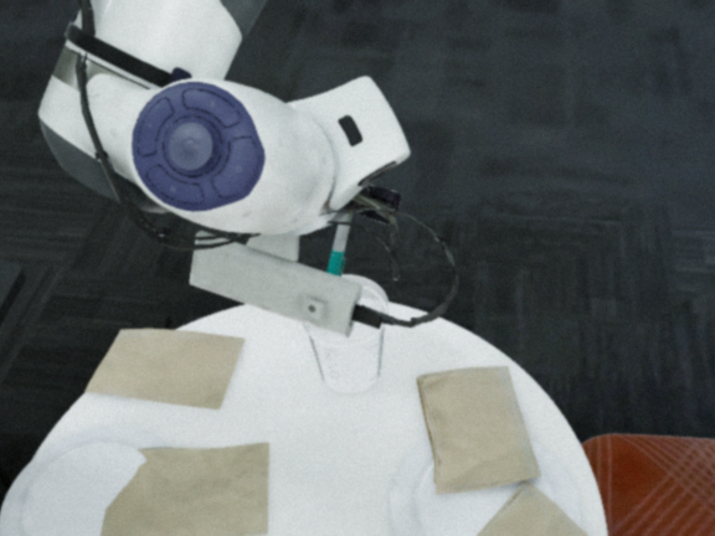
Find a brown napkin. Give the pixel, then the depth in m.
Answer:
(468, 437), 0.886 m

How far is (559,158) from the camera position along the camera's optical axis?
2.35 m

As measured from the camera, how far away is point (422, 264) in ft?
6.85

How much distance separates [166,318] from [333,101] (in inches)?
59.45

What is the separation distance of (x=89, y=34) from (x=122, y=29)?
0.066ft

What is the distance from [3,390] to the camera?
1.88 m

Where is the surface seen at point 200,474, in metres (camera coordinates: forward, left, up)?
(0.881, 0.164, -0.216)

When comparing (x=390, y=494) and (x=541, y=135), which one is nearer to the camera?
(x=390, y=494)

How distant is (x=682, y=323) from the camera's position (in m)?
1.92

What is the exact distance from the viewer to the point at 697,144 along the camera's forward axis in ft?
7.76

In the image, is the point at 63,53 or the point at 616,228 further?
the point at 616,228

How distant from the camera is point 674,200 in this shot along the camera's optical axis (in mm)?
2208

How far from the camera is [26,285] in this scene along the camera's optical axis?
2.10m

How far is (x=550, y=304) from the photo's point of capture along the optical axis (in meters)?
1.98

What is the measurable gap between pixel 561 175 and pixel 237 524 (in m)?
1.69

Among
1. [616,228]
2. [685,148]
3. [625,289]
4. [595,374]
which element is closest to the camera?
[595,374]

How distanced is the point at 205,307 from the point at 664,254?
1.13 metres

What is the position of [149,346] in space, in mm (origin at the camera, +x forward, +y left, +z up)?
(1012, 249, -94)
